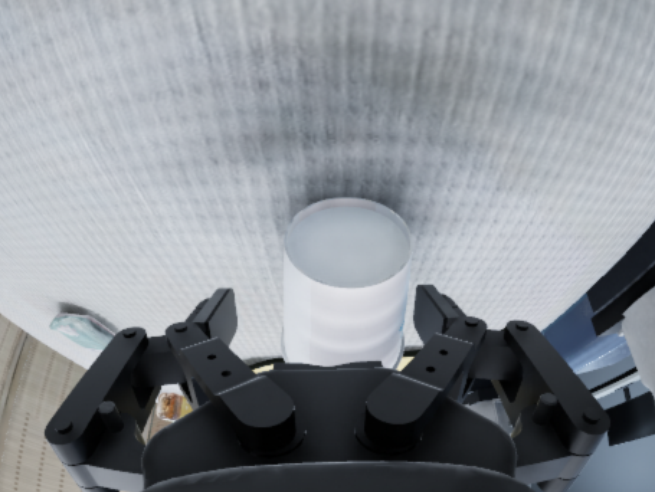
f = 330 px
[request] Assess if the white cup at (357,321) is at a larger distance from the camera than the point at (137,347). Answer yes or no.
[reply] yes
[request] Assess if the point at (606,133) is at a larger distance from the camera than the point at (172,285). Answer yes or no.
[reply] no
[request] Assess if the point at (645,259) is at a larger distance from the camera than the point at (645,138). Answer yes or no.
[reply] yes
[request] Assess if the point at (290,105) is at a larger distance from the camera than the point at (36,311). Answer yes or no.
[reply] no
